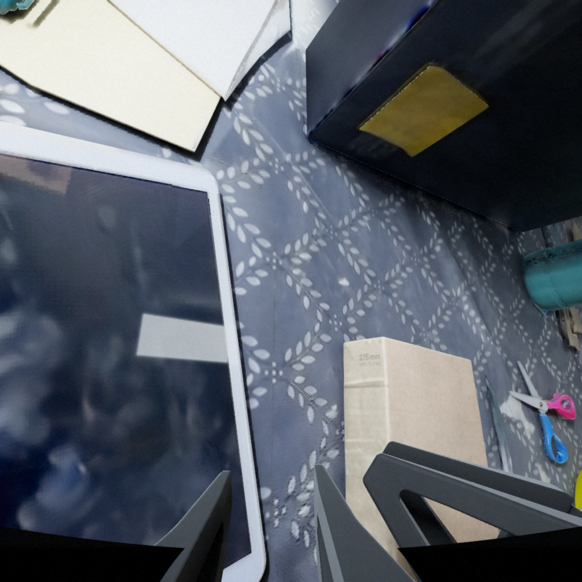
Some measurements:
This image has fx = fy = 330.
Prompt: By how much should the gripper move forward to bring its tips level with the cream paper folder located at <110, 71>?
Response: About 13.9 cm, forward only.

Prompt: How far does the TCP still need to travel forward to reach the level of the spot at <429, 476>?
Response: That'd be 1.2 cm.

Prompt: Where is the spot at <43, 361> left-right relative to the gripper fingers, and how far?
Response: Maybe 10.4 cm left.

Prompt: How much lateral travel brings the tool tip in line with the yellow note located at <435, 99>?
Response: For the yellow note located at <435, 99>: 11.9 cm right.

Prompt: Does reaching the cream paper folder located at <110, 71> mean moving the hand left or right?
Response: Left, that's it.

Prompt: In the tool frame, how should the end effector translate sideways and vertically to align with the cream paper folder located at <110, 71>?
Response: Aligning the claw with the cream paper folder located at <110, 71> in gripper coordinates takes 10.5 cm left and 17.2 cm up.

